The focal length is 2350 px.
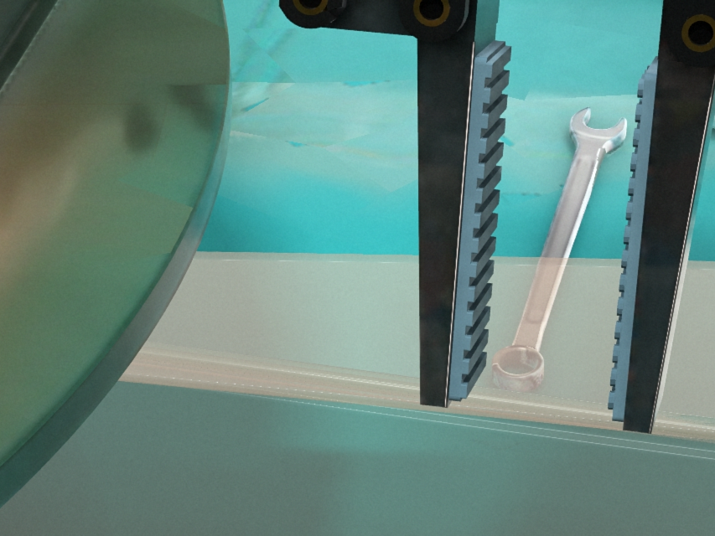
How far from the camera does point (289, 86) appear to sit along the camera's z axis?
751 mm

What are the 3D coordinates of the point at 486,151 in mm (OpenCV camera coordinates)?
(22, -19, 391)

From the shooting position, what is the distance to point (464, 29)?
1.262 feet

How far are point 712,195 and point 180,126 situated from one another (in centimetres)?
25.1

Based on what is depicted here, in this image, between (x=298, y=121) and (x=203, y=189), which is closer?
(x=203, y=189)

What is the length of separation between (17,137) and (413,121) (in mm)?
262

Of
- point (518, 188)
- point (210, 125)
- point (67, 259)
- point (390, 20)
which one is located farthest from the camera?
point (518, 188)

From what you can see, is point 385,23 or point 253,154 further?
point 253,154

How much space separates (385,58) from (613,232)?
0.120m

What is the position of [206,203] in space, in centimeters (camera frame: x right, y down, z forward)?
(-3.0, -1.3, 47.2)

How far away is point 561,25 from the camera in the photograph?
30.56 inches

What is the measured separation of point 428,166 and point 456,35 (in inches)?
0.89

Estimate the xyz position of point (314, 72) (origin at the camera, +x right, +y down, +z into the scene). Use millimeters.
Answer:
(-14, -63, 757)

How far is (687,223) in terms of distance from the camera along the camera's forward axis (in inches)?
15.16

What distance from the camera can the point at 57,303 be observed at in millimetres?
439

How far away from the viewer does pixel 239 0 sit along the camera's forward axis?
0.797 m

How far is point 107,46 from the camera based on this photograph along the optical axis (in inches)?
20.27

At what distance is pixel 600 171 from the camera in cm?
70.7

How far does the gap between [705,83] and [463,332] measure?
2.33 inches

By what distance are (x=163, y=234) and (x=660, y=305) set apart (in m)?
0.112

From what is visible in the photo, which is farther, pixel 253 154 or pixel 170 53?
pixel 253 154

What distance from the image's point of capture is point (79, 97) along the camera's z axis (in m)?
0.498

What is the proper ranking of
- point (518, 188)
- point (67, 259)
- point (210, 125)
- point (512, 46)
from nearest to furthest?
1. point (67, 259)
2. point (210, 125)
3. point (518, 188)
4. point (512, 46)
